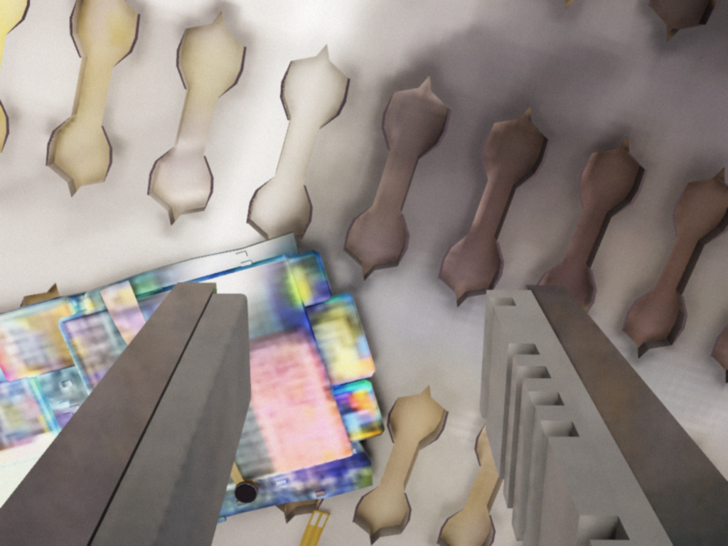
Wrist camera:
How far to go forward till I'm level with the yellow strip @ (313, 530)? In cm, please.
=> Approx. 4.8 centimeters.
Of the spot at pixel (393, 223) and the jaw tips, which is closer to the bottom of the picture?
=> The jaw tips.
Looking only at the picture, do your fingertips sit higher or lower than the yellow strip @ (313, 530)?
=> Higher.
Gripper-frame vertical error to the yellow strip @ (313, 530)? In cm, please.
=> 5.5 centimeters down.
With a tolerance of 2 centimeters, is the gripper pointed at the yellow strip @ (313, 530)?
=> No.
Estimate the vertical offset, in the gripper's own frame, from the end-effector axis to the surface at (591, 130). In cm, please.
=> 1.2 centimeters up.
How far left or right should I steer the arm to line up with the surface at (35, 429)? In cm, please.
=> 5.2 centimeters to the left.
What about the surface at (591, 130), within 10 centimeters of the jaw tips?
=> Yes.
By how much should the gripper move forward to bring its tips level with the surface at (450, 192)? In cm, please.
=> Approx. 4.9 centimeters.
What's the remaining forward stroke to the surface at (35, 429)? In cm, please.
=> Approx. 4.5 centimeters.
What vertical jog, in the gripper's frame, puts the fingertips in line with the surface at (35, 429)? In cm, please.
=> 3.4 centimeters down.
